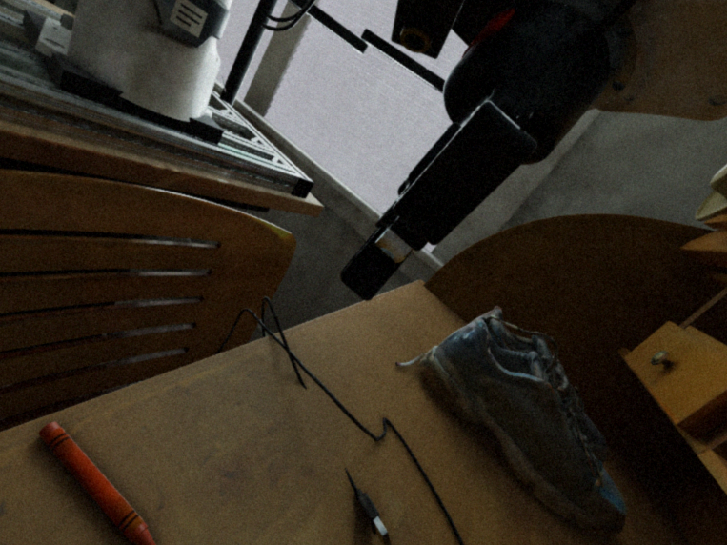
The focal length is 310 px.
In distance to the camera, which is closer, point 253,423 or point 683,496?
point 253,423

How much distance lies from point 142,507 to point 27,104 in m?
0.354

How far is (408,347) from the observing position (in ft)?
1.561

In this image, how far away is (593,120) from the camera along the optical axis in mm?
666

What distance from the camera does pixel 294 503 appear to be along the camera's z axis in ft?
0.727

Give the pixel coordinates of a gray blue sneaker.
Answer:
[588, 496]

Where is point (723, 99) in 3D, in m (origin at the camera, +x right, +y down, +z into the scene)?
(0.166, -0.081, 0.142)

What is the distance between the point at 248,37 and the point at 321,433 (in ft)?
2.585

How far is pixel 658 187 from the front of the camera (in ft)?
2.097

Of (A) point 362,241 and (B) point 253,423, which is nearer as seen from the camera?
(B) point 253,423

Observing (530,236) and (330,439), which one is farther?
(530,236)

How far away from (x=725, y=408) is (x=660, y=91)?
32.9 cm

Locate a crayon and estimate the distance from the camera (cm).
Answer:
[74,458], 16.7 cm

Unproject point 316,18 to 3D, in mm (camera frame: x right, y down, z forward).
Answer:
(-101, -556, 640)

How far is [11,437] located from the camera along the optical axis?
16.7cm

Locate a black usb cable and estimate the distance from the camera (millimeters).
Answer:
(364, 429), 272 millimeters

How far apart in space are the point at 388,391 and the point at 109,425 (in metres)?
0.256

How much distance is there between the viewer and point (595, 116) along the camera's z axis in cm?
65.9

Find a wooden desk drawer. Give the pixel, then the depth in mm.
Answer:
(687, 384), 356 mm

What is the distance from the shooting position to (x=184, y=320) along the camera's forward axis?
0.408m

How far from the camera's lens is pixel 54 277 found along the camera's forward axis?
0.283m
